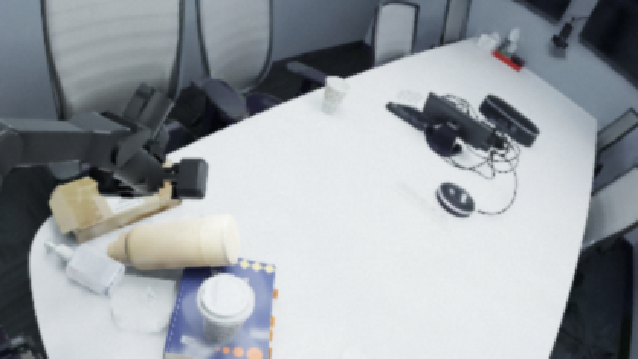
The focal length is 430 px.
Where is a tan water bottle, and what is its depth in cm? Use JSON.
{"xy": [191, 246], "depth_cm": 74.3}
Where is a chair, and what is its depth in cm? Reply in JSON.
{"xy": [402, 31], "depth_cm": 207.2}
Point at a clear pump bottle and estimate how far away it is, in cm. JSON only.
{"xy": [98, 266], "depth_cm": 74.4}
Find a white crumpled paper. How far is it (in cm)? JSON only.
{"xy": [145, 294], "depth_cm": 78.3}
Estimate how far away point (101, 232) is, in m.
0.836
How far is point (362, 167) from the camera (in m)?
1.287
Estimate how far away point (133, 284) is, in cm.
79.0
